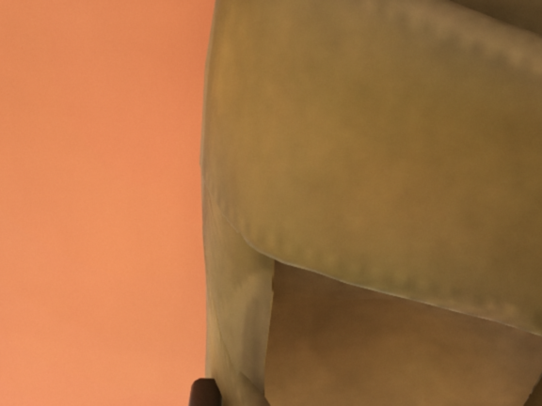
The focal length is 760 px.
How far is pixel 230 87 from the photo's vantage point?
0.384 feet

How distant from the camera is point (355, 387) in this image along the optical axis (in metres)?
0.183

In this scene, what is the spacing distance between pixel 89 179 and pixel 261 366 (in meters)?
0.108

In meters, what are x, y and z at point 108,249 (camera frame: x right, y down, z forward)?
(-0.050, 0.014, 0.233)

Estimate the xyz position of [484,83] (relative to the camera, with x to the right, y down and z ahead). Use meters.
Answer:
(0.027, -0.015, 0.096)

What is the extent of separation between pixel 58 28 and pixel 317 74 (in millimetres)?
102

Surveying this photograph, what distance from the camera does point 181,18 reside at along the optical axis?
18.0 cm

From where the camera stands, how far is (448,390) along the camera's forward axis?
184 millimetres

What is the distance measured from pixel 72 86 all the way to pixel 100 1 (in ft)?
0.085

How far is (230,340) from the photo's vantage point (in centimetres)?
13.0

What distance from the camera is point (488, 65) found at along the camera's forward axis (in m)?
0.095

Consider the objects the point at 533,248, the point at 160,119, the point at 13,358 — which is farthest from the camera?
the point at 13,358

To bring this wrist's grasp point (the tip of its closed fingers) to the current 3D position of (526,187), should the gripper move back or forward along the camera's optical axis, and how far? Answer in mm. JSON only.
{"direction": "back", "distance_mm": 64}

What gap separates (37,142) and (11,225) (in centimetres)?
3.4

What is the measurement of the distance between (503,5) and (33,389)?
0.228 meters

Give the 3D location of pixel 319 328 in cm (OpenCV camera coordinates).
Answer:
(1.1, 2.8, 17.0)

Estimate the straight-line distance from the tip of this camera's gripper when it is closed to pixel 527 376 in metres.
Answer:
0.032

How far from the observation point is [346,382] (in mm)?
182

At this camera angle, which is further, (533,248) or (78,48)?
(78,48)

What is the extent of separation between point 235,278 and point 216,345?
23mm

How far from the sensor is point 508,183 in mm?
102

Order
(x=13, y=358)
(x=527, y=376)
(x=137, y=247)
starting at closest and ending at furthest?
(x=527, y=376) < (x=137, y=247) < (x=13, y=358)

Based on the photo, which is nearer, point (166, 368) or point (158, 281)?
point (158, 281)

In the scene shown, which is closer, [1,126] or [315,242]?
[315,242]

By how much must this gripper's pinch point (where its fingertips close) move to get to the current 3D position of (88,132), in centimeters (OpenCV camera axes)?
(-7.6, -6.3, 3.7)

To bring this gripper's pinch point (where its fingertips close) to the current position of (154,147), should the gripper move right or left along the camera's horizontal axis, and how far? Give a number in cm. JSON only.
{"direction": "left", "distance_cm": 5.9}

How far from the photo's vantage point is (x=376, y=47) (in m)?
0.096
